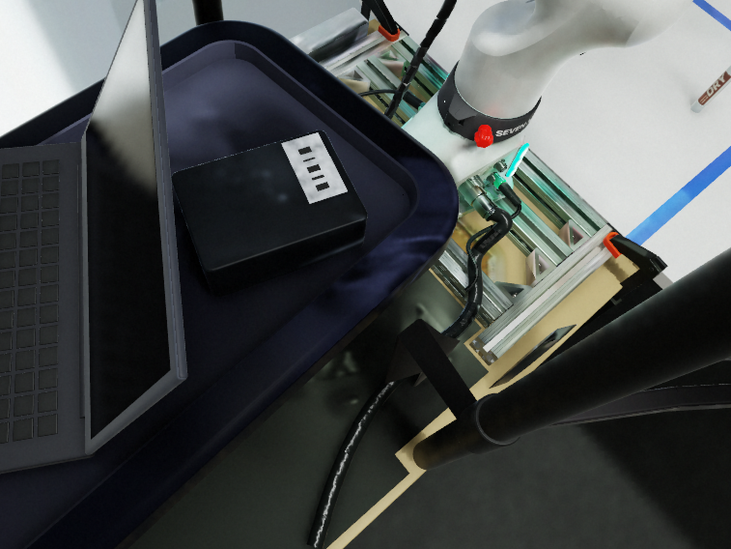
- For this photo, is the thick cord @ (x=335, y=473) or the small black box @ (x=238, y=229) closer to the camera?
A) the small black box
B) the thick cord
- A
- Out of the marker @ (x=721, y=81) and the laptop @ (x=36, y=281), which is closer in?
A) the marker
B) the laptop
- B
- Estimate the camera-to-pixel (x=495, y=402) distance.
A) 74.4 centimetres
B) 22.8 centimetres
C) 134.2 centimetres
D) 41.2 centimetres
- D
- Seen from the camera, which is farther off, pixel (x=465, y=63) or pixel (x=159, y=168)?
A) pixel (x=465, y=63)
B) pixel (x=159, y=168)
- A
